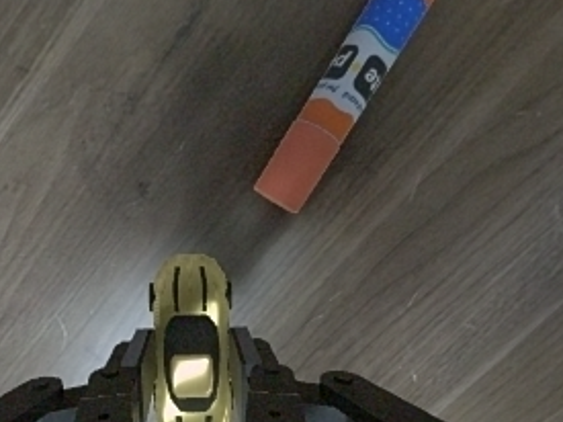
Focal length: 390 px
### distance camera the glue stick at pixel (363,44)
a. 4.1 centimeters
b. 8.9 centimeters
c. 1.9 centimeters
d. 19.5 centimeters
d

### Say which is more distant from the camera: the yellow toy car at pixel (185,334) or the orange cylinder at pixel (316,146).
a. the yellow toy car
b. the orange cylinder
b

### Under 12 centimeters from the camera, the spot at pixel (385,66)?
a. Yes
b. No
b

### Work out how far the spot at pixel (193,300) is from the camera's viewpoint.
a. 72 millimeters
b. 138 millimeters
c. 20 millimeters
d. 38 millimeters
b

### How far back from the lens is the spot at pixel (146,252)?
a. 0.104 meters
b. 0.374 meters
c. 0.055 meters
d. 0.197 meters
d

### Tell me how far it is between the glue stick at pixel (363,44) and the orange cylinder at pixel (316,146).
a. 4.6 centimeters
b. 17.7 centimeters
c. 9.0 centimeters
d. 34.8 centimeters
a

